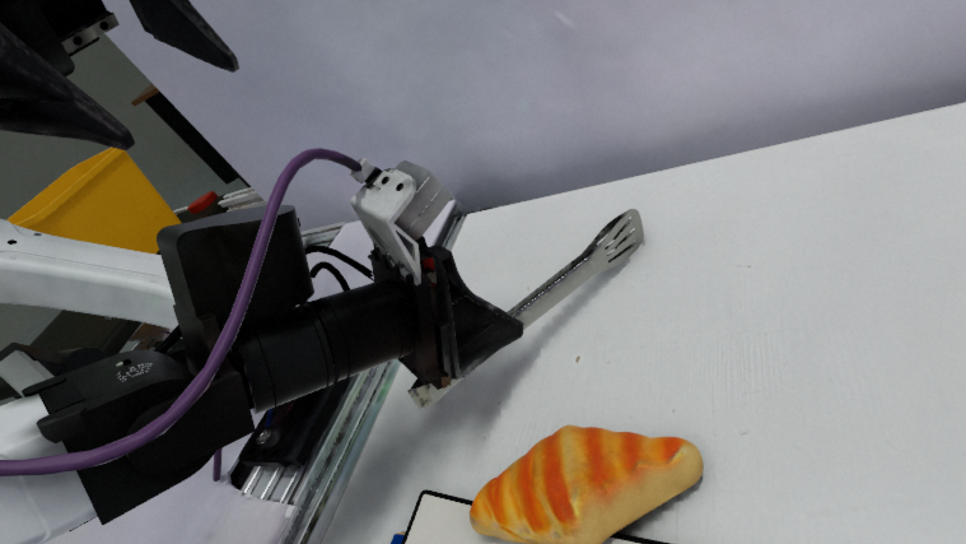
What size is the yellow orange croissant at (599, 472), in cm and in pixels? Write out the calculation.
True span ≈ 12.3 cm
Edges: (499, 538), (657, 436)
Apparent span = √((657 − 499)² + (538 − 436)²) = 188 px
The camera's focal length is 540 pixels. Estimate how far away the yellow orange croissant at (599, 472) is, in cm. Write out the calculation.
Depth = focal length × true span ÷ apparent span = 540 × 12.3 ÷ 188 = 35.3 cm
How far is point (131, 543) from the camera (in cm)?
55.2
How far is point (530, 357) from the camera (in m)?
0.506
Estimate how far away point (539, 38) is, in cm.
59.9
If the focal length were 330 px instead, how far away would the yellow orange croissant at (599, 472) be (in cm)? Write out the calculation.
Depth = focal length × true span ÷ apparent span = 330 × 12.3 ÷ 188 = 21.6 cm
